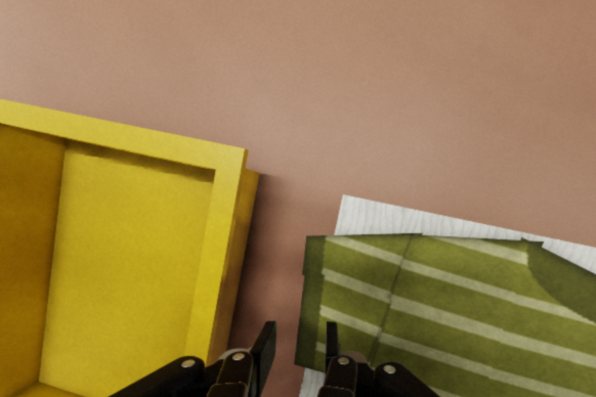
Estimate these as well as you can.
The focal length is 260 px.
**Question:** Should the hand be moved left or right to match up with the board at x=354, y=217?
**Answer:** Right, I think.

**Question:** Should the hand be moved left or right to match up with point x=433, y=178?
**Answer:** Right, I think.

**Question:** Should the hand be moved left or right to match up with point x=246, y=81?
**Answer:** Left, I think.

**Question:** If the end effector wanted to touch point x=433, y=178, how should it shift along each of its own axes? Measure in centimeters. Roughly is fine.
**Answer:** The hand-frame displacement from the fingertips to point x=433, y=178 is 13 centimeters right, 11 centimeters up and 13 centimeters forward.

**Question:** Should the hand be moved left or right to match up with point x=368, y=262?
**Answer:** Right, I think.

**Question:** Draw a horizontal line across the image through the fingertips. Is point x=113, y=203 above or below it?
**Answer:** Point x=113, y=203 appears above the fingertips in the image.

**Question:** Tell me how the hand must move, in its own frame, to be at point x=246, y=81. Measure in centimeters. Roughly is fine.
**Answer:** Shift 7 centimeters left, 22 centimeters up and 15 centimeters forward.

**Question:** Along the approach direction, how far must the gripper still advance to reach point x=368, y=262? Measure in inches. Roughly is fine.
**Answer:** 1 inch forward.

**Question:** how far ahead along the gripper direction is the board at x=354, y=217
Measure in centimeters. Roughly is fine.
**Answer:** Looks like 3 centimeters.

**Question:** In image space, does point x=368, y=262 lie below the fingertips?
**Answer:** No.

